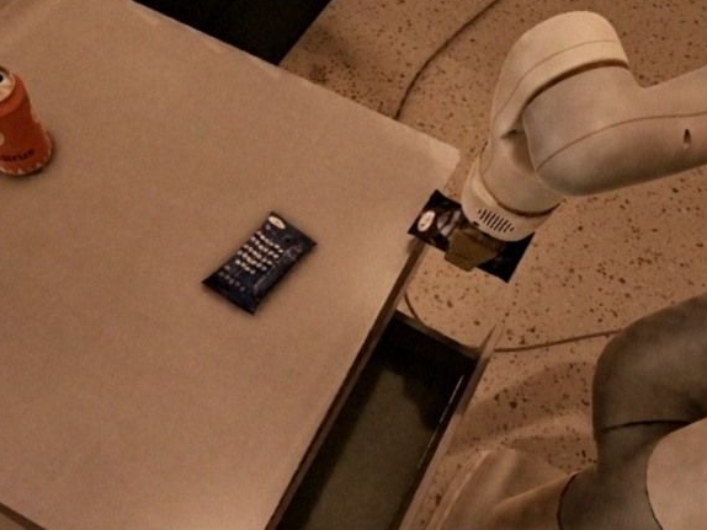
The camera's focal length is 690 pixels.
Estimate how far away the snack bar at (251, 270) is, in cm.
81.7
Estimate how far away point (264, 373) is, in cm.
71.3
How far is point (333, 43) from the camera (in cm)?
211.3
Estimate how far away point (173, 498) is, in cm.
64.7
